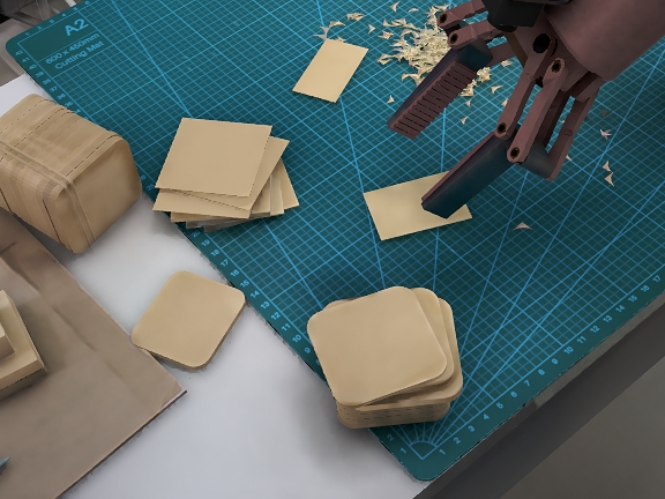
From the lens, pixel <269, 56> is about 72.5 centimetres away.
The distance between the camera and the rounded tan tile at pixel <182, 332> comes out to 58.8 centimetres.
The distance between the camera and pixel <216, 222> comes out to 63.1 centimetres.
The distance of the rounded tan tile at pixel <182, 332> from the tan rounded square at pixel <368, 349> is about 11.9 centimetres.
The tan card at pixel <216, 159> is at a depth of 64.8 centimetres.
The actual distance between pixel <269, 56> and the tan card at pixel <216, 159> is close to 11.4 centimetres.
